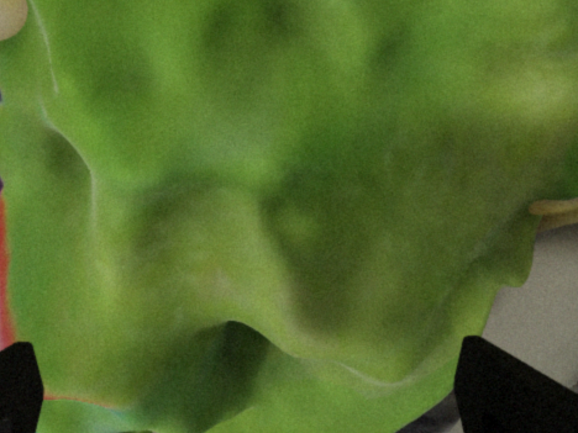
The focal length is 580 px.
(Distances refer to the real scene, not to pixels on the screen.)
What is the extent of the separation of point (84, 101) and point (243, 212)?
64 millimetres

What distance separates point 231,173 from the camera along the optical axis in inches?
7.18

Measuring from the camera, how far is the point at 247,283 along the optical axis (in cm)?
21.2

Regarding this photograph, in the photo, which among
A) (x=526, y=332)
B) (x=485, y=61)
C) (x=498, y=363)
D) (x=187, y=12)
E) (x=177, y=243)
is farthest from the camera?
(x=526, y=332)

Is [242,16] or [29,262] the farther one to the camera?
[29,262]

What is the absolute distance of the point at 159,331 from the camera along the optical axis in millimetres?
202

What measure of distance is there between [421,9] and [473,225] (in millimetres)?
84

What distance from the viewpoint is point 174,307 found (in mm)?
204

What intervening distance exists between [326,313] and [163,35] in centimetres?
10.9

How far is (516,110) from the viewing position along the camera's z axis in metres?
0.22

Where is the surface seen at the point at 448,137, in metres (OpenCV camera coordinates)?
(0.062, -0.030, 0.226)

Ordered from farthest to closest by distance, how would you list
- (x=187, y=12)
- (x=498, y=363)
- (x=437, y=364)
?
(x=437, y=364)
(x=187, y=12)
(x=498, y=363)

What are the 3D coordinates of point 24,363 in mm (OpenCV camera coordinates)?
(-50, 28, 107)

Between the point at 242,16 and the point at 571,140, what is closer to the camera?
the point at 242,16

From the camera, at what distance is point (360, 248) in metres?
0.20

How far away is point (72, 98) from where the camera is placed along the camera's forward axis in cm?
16.8

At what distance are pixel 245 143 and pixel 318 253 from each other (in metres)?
0.05

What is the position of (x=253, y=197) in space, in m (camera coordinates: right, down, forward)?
(-0.012, -0.006, 0.197)

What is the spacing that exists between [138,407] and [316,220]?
88 mm

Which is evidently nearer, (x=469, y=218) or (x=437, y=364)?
(x=469, y=218)

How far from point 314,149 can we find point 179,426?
115 mm

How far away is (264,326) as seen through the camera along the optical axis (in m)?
0.22

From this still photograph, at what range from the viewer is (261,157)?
0.18m
